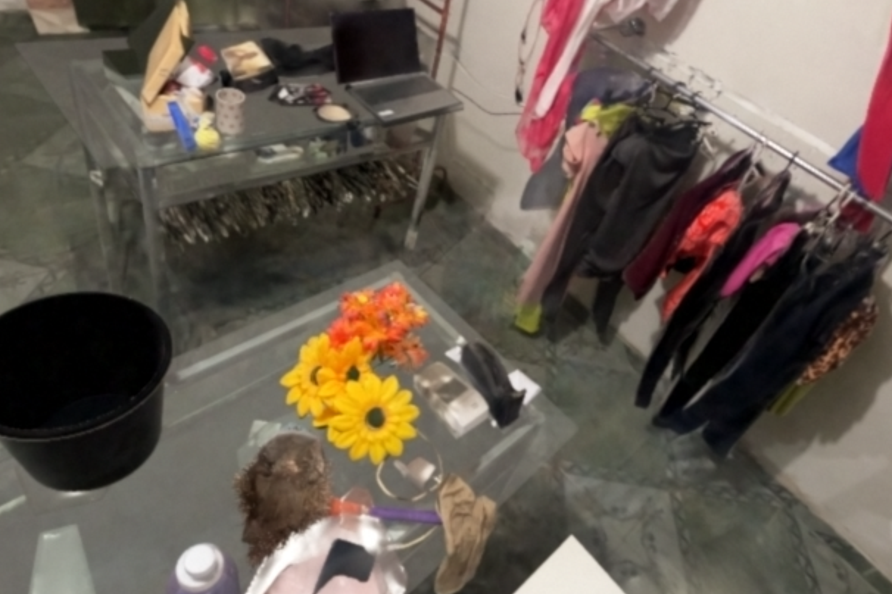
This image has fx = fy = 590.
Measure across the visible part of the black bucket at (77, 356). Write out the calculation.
Actual size ≈ 27.5 cm
Edges: (42, 485), (71, 292)
Size in the image = √((71 - 42)² + (485 - 292)²) = 195 px
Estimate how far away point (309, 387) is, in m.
0.940
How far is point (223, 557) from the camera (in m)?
0.653
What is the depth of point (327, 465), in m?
1.006
